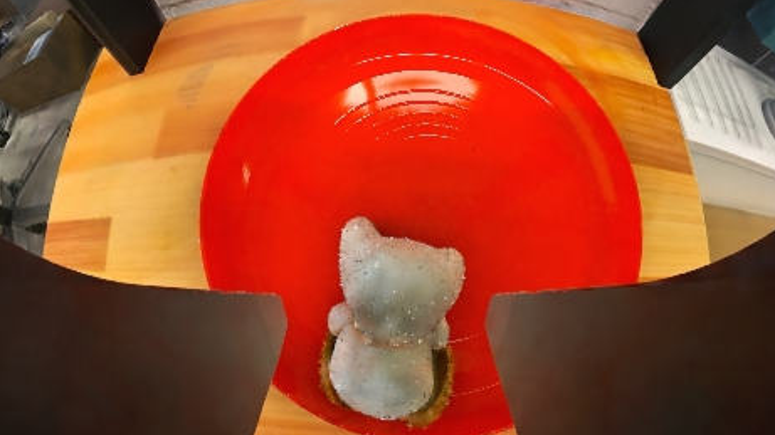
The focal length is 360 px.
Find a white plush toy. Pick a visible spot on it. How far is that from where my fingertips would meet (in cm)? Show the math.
Where the fingertips would meet: pixel (385, 309), depth ≈ 9.8 cm
White plush toy: pixel (400, 279), depth ≈ 9.6 cm
Ahead = object depth − fingertip depth = 9.6 − 9.8 = -0.2 cm
Right of the fingertips ≈ 0.4 cm
Down from the fingertips ≈ -0.8 cm
Straight-line distance = √(ahead² + right² + down²) = √((-0.2)² + 0.4² + (-0.8)²) = 0.9 cm
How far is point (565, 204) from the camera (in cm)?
14.5
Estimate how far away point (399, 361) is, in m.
0.103
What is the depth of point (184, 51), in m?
0.163
